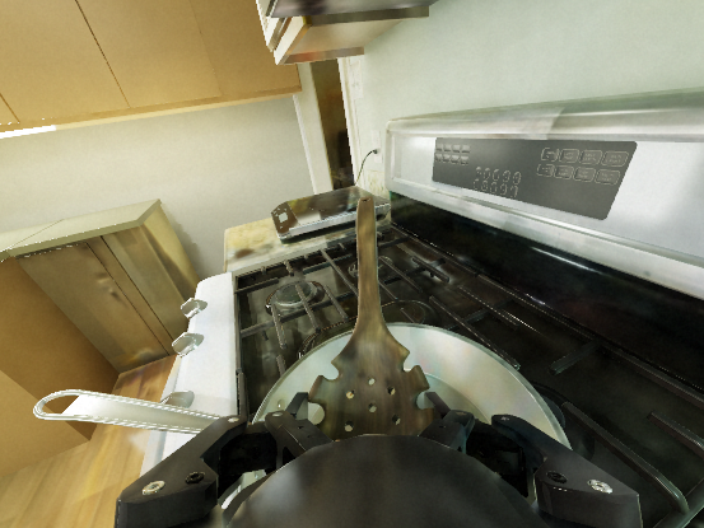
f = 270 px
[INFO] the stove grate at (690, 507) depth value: 196 mm
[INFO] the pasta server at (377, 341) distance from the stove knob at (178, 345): 423 mm
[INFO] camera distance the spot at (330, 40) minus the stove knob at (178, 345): 365 mm
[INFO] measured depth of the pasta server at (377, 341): 178 mm
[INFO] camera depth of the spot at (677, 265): 251 mm
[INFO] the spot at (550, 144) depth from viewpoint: 345 mm
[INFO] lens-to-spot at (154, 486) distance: 73 mm
